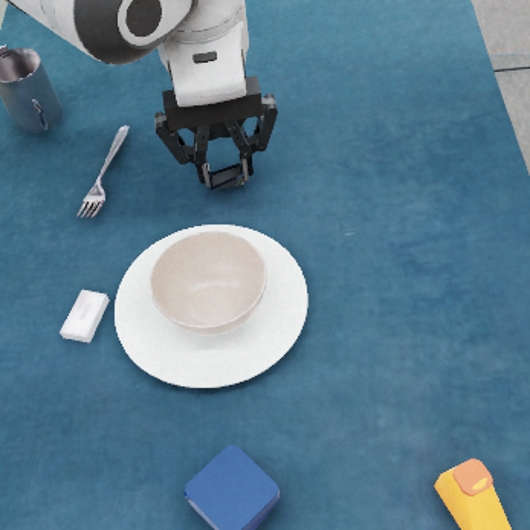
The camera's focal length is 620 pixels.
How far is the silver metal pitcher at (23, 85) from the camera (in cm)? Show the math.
Real size: about 12.1 cm
Opposite edges: (4, 44), (45, 131)
Size in pixels = sqrt((45 - 4)^2 + (131 - 44)^2) = 96 px
Depth = focal length * real size / size in pixels = 620 * 12.1 / 96 = 78.1 cm
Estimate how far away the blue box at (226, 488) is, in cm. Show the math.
Real size: about 7.3 cm
Opposite edges: (204, 466), (260, 522)
Size in pixels = sqrt((260 - 204)^2 + (522 - 466)^2) = 79 px
Depth = focal length * real size / size in pixels = 620 * 7.3 / 79 = 57.3 cm
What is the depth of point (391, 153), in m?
0.774
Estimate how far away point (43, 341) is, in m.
0.679
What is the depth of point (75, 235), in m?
0.748
